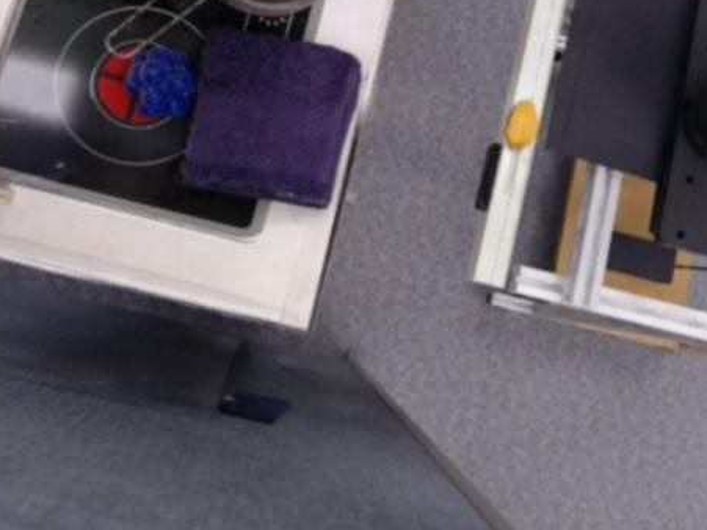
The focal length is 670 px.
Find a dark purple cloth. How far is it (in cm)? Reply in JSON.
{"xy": [264, 149], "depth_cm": 43.8}
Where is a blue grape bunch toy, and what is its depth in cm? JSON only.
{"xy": [154, 68], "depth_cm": 41.4}
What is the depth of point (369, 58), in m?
0.475
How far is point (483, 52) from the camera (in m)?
1.173
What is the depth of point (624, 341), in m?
1.142
